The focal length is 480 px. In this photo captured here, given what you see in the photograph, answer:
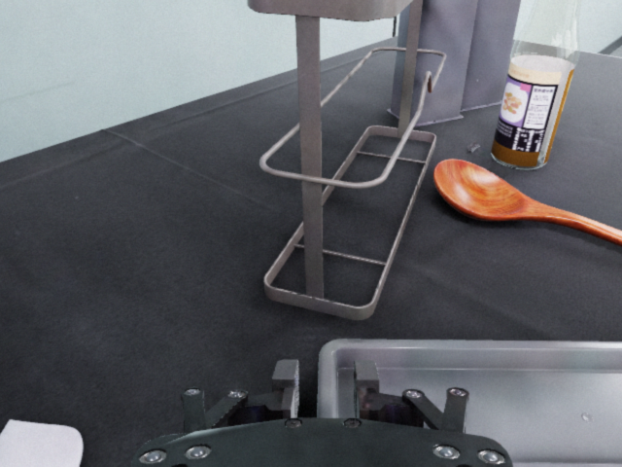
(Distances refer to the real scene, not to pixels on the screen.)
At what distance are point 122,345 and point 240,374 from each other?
0.064 meters

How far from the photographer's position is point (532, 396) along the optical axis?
0.214m

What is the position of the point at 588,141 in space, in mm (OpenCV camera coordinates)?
(256, -85, 438)

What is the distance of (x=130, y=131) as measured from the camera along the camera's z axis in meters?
0.466

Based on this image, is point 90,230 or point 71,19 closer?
point 90,230

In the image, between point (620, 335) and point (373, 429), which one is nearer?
point (373, 429)

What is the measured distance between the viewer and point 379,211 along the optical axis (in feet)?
1.131

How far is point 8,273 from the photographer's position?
0.294 meters

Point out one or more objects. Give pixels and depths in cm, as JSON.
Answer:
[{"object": "wooden spoon", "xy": [477, 183], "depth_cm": 35.8}, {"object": "bottle", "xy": [537, 54], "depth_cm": 34.2}, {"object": "utensil holder", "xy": [306, 99], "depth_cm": 20.0}]

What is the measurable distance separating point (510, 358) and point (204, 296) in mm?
163

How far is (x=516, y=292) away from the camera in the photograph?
0.272 m

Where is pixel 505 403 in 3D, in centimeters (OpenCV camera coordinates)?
(8.6, 7.5, 21.1)

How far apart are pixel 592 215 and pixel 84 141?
16.81 inches

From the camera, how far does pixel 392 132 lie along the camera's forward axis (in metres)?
0.448

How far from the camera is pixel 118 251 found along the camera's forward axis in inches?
12.24

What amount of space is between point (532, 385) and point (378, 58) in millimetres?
541

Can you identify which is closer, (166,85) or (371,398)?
(371,398)

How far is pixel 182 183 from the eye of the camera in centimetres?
38.3
